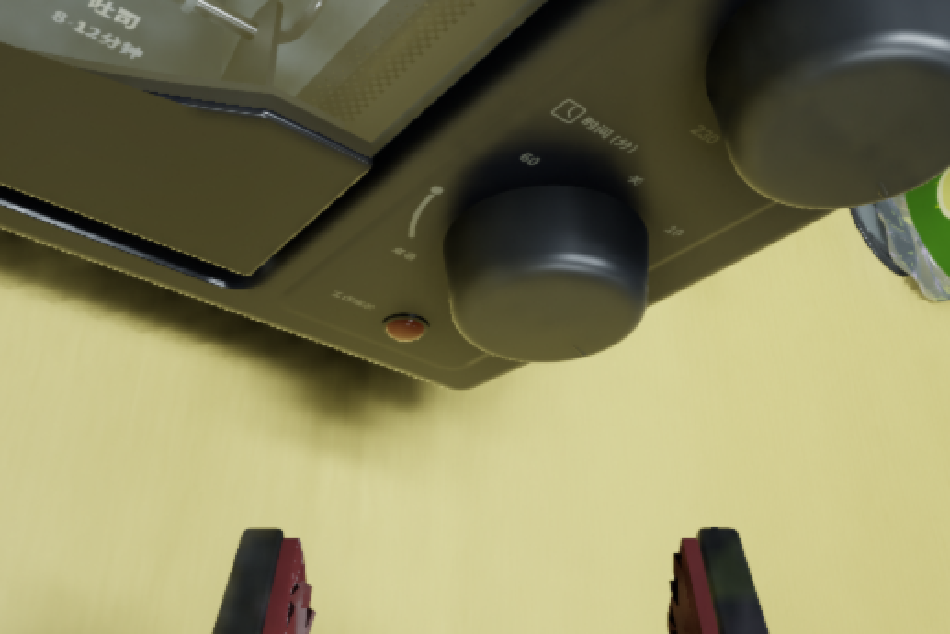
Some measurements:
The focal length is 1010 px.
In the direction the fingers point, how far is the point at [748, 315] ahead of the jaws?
Something like 22.6 cm.
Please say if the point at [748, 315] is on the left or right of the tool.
That's right.
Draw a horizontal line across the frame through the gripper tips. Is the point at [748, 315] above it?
Yes.
